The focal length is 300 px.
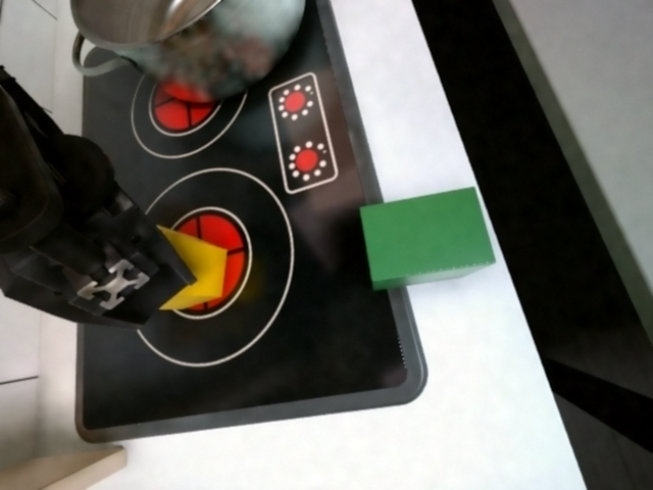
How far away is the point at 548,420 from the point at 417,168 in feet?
0.365

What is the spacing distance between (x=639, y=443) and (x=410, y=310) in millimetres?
366

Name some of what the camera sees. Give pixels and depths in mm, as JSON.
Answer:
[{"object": "green block", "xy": [413, 231], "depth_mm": 95}]

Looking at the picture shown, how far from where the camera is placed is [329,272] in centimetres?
13.8

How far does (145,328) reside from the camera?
162 mm

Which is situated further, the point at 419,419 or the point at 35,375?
the point at 35,375

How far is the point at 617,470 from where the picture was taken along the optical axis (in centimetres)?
50.4

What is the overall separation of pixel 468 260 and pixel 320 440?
0.100 m

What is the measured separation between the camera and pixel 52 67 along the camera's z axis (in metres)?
0.243

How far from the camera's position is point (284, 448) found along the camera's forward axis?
13.2 centimetres

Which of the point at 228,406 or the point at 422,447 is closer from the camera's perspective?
the point at 422,447

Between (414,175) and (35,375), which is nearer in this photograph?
(414,175)

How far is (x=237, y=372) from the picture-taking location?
141 millimetres

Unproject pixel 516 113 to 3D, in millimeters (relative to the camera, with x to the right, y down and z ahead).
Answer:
(430, -296, 667)

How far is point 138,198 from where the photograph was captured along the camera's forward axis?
182mm

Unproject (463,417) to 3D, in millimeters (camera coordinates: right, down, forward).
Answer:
(54, 67, 115)

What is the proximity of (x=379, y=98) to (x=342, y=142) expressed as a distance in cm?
3.1

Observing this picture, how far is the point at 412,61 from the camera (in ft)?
0.498
